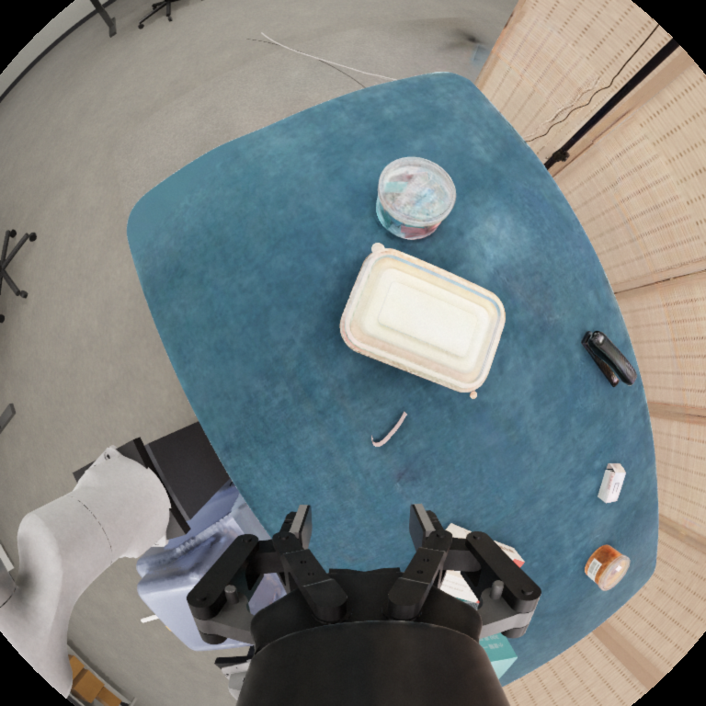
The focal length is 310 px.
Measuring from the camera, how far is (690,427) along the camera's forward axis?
0.593 metres

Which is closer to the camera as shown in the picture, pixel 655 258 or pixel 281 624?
pixel 281 624

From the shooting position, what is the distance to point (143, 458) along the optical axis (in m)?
0.384

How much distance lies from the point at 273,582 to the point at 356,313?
616 mm

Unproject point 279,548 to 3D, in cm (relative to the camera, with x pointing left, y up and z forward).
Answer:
(3.5, -9.3, 12.4)

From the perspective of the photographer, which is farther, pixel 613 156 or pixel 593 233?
pixel 593 233

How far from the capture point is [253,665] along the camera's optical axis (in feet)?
0.163

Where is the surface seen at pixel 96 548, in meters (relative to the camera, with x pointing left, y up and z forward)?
(0.298, -0.228, 0.221)

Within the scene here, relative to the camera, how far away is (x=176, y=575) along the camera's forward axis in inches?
15.10

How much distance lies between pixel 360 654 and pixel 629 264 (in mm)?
1168

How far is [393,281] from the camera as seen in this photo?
0.340m

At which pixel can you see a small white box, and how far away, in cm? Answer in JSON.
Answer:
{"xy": [609, 483], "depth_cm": 38.9}

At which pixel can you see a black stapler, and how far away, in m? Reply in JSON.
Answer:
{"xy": [620, 367], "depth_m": 0.361}

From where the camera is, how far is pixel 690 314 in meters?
0.518

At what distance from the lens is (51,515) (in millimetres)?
194

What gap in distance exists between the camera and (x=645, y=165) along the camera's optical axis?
1.470 feet

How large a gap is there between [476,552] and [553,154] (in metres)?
0.947

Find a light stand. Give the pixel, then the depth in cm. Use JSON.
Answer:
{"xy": [560, 153], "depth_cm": 58.1}

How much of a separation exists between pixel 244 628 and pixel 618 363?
545mm
